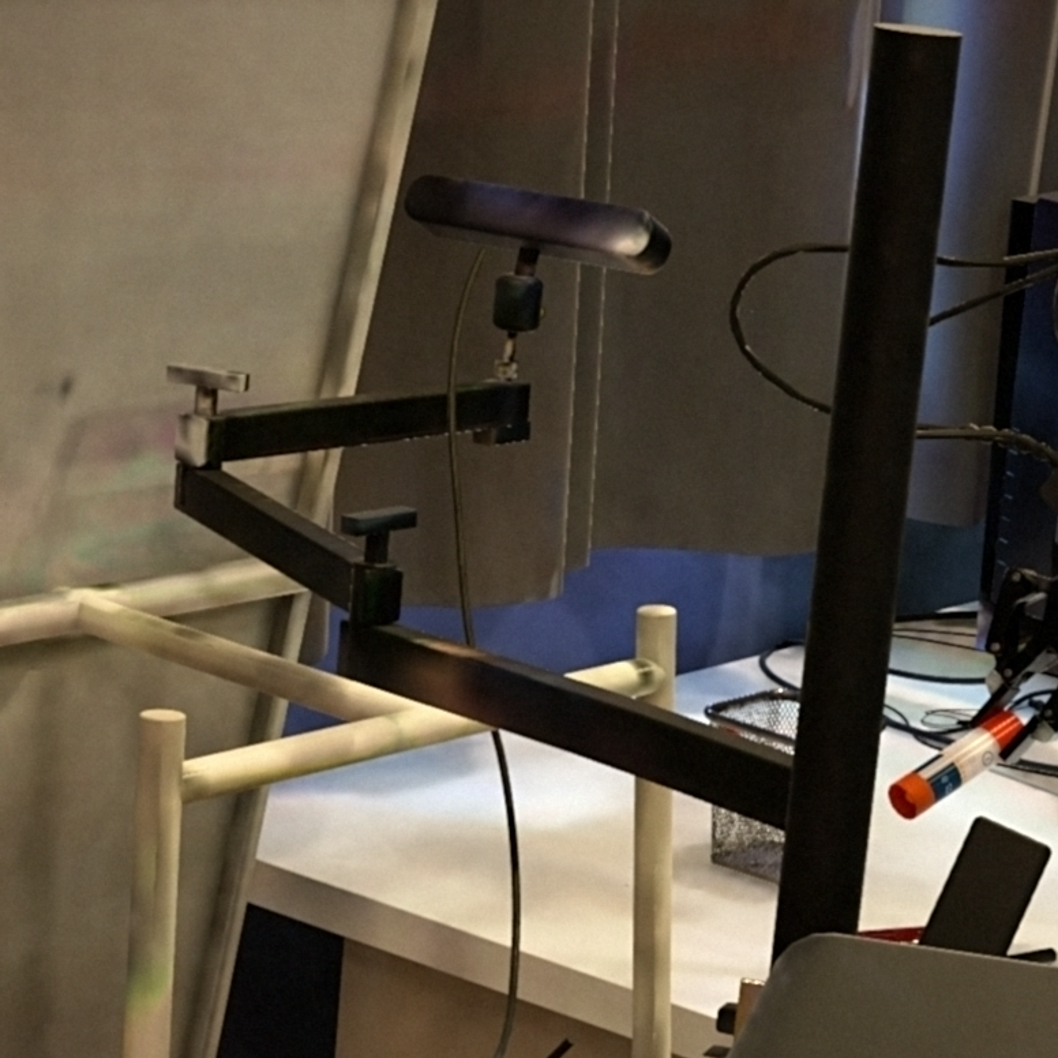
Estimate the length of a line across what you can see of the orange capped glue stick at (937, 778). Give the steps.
True size ~ 8.1 cm
Endpoints: (893, 808), (995, 740)
Size in pixels = sqrt((995 - 893)**2 + (808 - 740)**2) = 123 px
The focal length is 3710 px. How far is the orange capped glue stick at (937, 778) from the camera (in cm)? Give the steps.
Depth = focal length * true size / size in pixels = 3710 * 8.1 / 123 = 244.3 cm
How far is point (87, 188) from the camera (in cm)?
192.3
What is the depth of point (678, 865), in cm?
252.3
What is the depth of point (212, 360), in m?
2.052
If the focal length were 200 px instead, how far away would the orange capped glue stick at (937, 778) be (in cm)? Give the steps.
Depth = focal length * true size / size in pixels = 200 * 8.1 / 123 = 13.2 cm
